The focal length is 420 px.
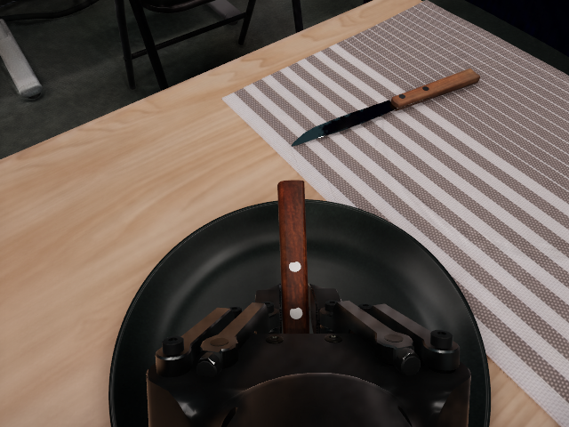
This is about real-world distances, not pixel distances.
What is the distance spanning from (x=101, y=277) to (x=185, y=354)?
0.207 m

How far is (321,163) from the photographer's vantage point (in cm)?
36.1

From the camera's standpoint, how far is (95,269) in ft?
0.993

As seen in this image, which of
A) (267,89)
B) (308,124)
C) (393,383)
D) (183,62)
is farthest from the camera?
(183,62)

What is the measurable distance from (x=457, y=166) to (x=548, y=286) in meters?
0.117

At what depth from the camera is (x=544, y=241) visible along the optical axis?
1.032ft

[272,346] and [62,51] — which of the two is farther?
[62,51]

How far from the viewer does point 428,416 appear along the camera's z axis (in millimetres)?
107

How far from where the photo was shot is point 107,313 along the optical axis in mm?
283

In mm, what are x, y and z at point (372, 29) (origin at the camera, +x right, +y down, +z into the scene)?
(101, -210, 483)

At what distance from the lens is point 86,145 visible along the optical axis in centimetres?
37.6

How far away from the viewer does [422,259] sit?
0.278m

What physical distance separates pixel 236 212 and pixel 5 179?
209 mm

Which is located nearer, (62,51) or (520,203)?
(520,203)

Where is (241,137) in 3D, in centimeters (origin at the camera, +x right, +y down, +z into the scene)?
(-3.9, -6.9, 38.2)

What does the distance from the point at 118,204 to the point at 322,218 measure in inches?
6.46

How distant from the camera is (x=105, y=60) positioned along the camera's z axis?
1454 mm

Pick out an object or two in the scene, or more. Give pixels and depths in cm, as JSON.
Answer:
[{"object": "folding chair", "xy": [176, 8], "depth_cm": 90.3}, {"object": "knife", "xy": [412, 97], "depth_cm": 39.7}, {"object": "fork", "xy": [295, 193], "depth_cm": 25.7}]
